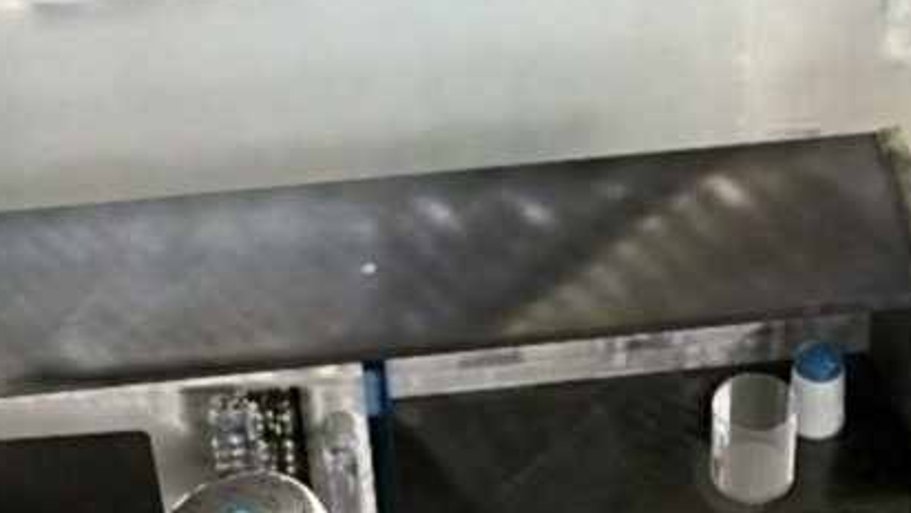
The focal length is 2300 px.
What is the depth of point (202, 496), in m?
1.024
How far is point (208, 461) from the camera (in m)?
1.237
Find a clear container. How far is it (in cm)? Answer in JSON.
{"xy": [746, 441], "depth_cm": 129.5}
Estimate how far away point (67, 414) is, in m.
1.207
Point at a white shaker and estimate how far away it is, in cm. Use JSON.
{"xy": [812, 412], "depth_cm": 135.1}
